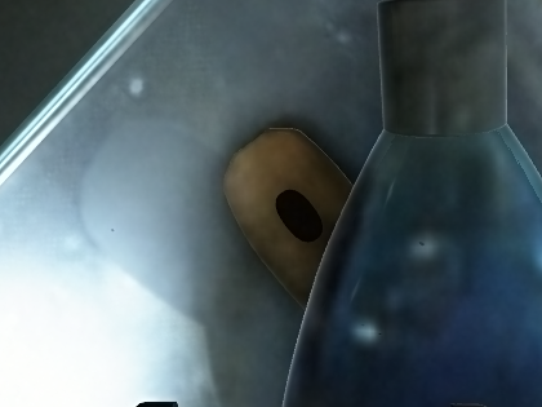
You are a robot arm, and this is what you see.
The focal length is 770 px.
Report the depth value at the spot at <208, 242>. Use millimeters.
249 millimeters
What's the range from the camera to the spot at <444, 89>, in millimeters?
174 millimeters
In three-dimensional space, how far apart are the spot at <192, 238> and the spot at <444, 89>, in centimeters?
10.5 centimeters
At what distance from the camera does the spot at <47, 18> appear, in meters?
0.185 meters
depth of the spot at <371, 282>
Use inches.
7.3 inches
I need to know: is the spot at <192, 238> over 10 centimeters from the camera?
yes
